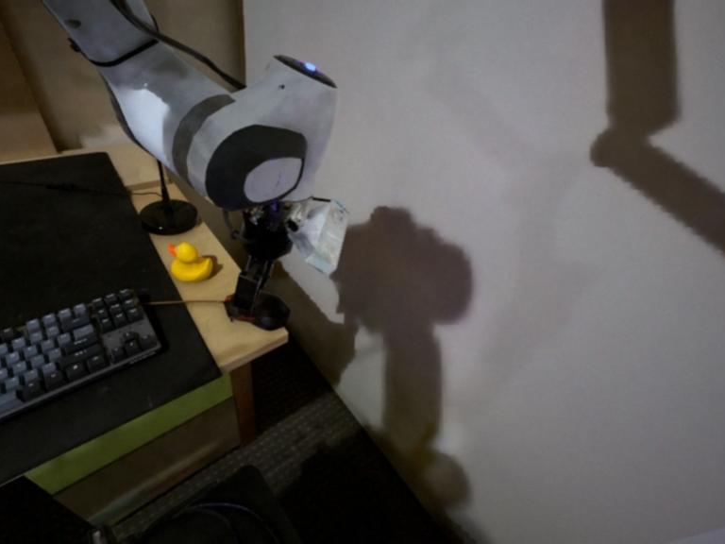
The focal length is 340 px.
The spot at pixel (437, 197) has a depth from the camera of 66.1cm.
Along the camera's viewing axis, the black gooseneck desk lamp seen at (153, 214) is 69.4cm out.
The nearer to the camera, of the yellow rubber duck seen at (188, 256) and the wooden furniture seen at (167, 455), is the yellow rubber duck.
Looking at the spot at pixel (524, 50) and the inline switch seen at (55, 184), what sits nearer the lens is the spot at pixel (524, 50).
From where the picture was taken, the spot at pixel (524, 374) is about 65.2cm away.
